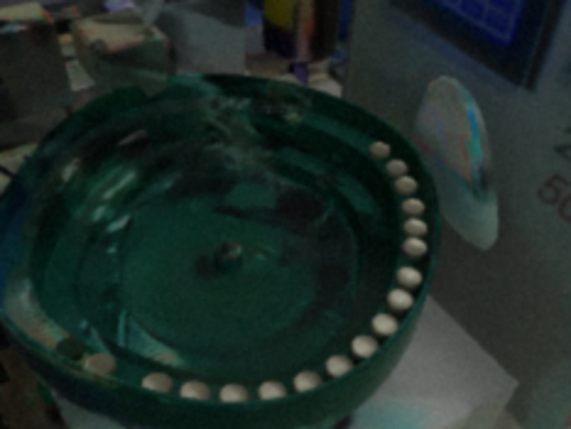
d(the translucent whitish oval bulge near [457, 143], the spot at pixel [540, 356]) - 19.8 cm.
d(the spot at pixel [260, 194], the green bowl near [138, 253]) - 10.5 cm.
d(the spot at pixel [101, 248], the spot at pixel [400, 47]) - 28.1 cm.
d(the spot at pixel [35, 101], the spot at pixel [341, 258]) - 24.4 cm.
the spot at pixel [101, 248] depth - 43.1 cm.
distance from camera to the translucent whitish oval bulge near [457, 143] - 41.4 cm.
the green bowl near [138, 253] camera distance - 42.9 cm.
